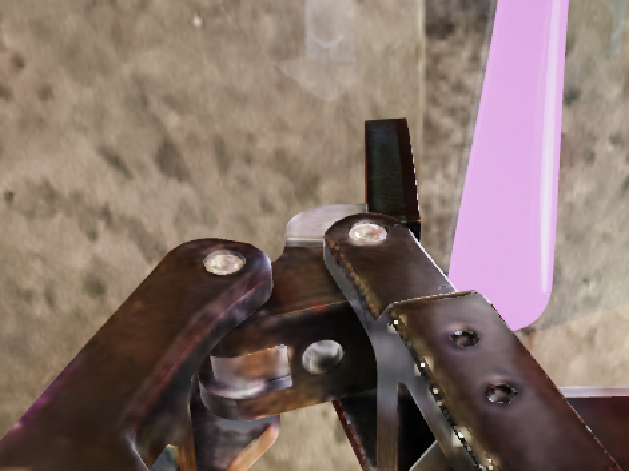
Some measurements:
How far is pixel x=182, y=402 from where the picture was taken? I need it in centimeters. Tell me briefly.
Pixel x=182, y=402 sits about 10.3 centimeters away.

In three-dimensional space, how far apart are pixel x=610, y=460 and pixel x=466, y=412? I need it in centimeters. Tell me briefly.
That's roughly 1.3 centimeters.

Compute the depth of the purple utensil at x=504, y=271 in camera coordinates. I need it in centimeters. Tell me briefly.
That's 20.0 centimeters.

Looking at this photo, what's the depth of pixel x=466, y=412? I need it in centimeters. Tell me briefly.
8.5 centimeters.

Which has the lower depth value, pixel x=283, y=378 or pixel x=610, y=460? Tell me briefly.
Should be pixel x=610, y=460.

